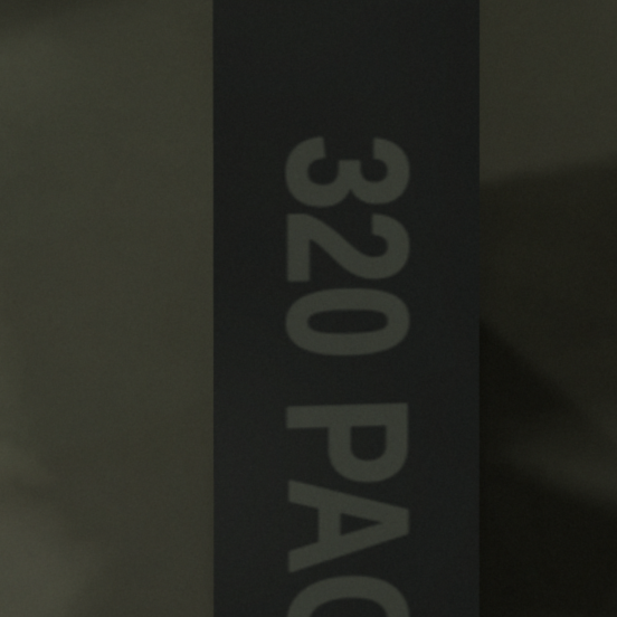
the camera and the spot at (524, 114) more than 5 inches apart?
yes
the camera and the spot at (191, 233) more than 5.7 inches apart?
yes
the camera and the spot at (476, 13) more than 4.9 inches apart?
no
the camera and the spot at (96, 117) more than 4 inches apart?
yes
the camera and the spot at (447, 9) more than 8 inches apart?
no
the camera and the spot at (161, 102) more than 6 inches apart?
yes
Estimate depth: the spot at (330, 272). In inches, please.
3.1
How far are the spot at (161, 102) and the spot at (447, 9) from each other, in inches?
5.4
